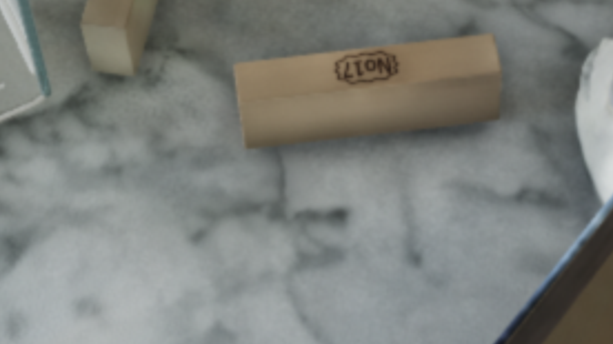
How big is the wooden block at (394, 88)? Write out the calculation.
Actual size: about 7.5 cm
Opposite edges: (237, 106), (501, 76)
Size in the image = sqrt((501 - 237)^2 + (106 - 76)^2) = 266 px
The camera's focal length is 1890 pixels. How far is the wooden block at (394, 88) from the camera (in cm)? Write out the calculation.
Depth = focal length * actual size / size in the image = 1890 * 7.5 / 266 = 53.3 cm
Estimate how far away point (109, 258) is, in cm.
53.7
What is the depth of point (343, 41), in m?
0.57
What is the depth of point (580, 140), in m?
0.53
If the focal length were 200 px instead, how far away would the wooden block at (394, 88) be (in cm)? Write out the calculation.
Depth = focal length * actual size / size in the image = 200 * 7.5 / 266 = 5.6 cm
